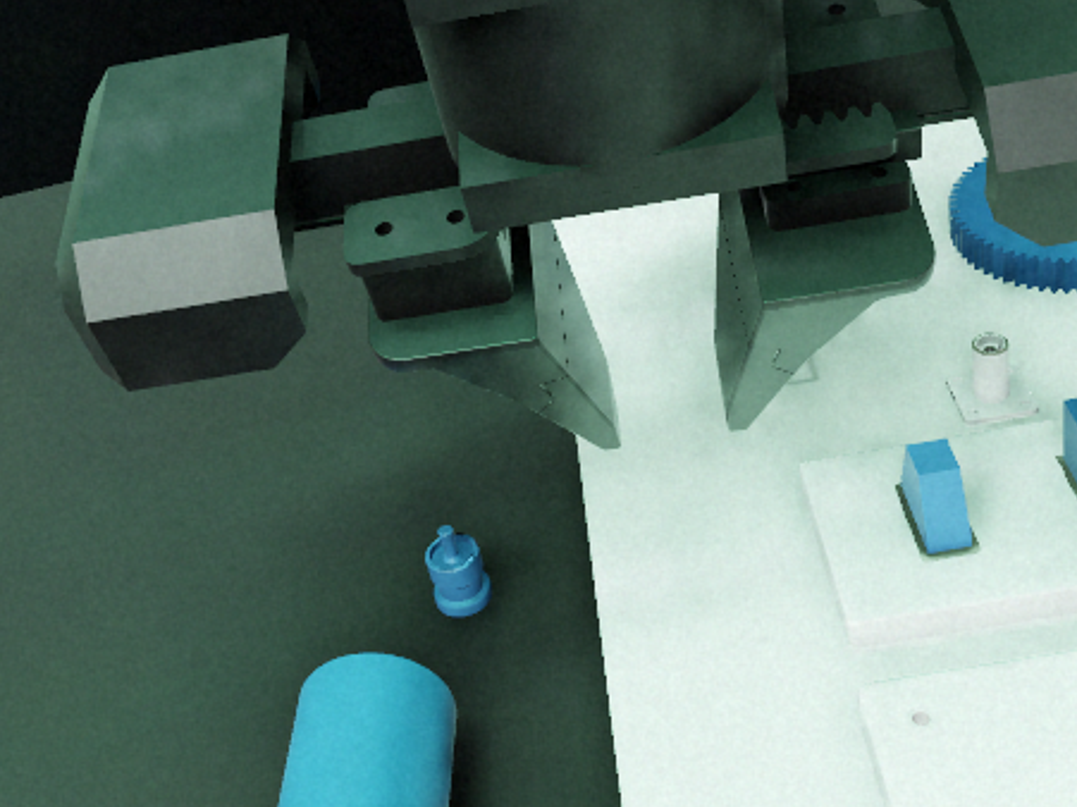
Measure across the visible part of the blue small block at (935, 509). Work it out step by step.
Real size: about 2.3 cm
Endpoints: (924, 442), (943, 551)
Apparent size = sqrt((943 - 924)^2 + (551 - 442)^2) = 111 px
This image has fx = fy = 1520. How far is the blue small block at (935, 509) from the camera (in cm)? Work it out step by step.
Depth = focal length * real size / apparent size = 1520 * 2.3 / 111 = 31.5 cm
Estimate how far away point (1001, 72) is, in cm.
22.5
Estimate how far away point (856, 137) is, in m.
0.240
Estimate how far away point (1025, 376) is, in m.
0.371
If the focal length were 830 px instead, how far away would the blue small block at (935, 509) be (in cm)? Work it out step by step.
Depth = focal length * real size / apparent size = 830 * 2.3 / 111 = 17.2 cm
